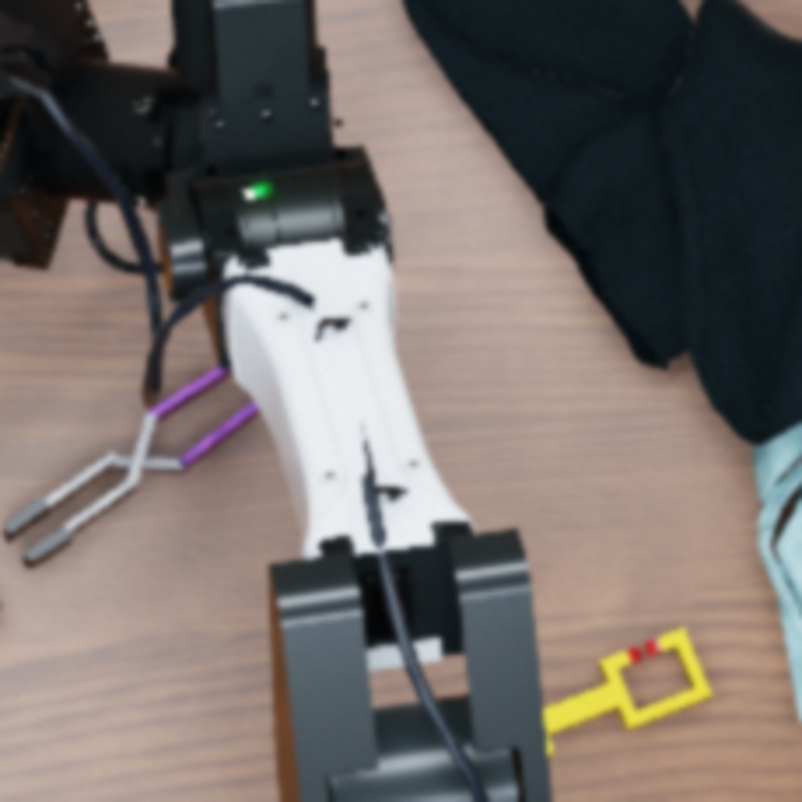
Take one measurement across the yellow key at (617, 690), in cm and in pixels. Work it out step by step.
Actual size: about 3.2 cm
Opposite edges: (604, 658), (632, 728)
Size in pixels = sqrt((632 - 604)^2 + (728 - 658)^2) = 75 px
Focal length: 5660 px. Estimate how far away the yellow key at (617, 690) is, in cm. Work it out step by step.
Depth = focal length * actual size / size in pixels = 5660 * 3.2 / 75 = 241.5 cm
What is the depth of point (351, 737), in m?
2.00
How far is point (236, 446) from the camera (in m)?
2.47
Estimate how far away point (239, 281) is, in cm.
213.5
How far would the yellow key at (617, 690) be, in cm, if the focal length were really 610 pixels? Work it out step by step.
Depth = focal length * actual size / size in pixels = 610 * 3.2 / 75 = 26.0 cm
